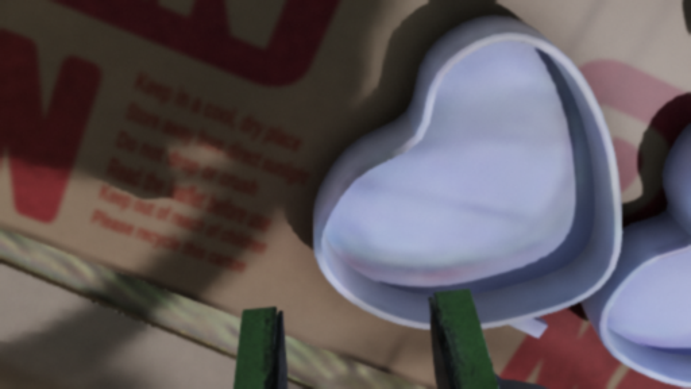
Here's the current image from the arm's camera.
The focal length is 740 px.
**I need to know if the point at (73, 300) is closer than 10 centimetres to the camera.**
No.

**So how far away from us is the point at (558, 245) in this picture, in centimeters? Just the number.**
21.6

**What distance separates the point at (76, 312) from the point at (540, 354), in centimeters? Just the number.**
14.6

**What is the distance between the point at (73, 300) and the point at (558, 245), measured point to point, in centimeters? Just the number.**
14.6

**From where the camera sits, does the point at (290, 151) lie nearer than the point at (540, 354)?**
Yes.

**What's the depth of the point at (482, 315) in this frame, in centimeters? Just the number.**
21.2

